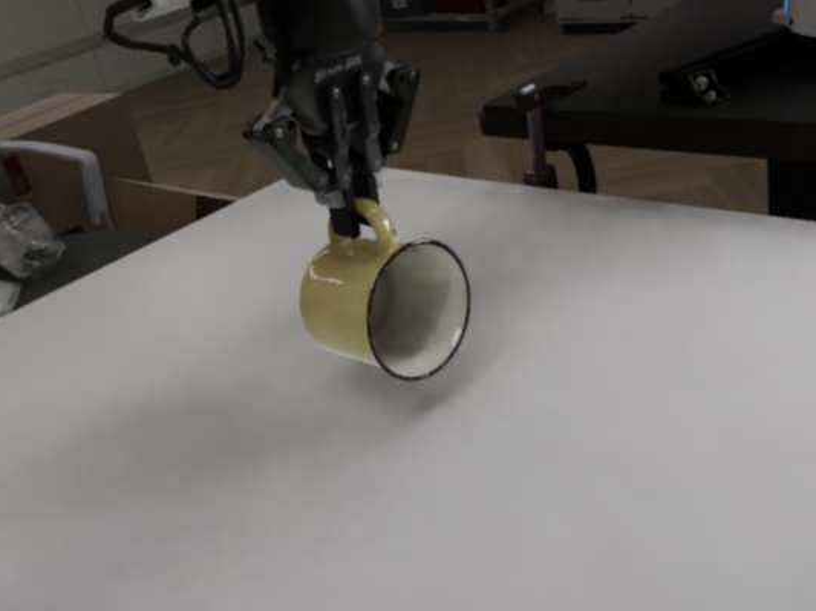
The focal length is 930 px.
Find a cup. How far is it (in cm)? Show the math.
Location: (408, 320)
Edges: (312, 259), (466, 327)
Span in the image = sqrt((466 - 312)^2 + (327 - 259)^2) = 168 px
Actual span: about 11.9 cm
Distance from the camera = focal length * actual span / span in the image = 930 * 11.9 / 168 = 65.9 cm
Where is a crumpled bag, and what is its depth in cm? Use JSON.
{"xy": [5, 244], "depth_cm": 191.0}
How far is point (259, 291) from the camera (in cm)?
91.1
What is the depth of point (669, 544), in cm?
49.2
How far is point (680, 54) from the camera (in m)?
1.05
